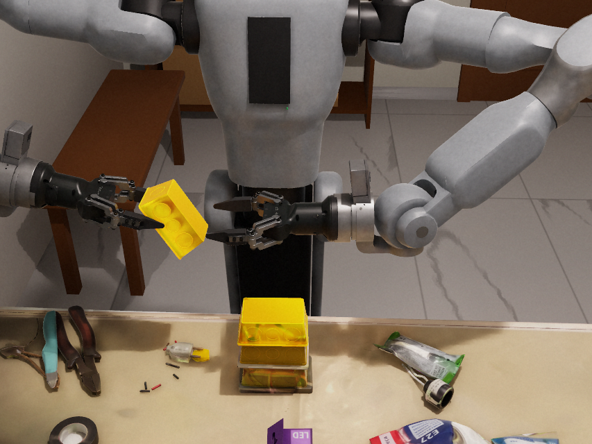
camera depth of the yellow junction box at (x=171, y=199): 1.0m.
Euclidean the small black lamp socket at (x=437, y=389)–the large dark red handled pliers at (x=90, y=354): 0.6m.
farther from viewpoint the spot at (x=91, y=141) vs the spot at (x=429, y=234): The spot at (x=91, y=141).
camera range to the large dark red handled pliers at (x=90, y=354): 1.2m.
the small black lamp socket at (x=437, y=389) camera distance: 1.1m.
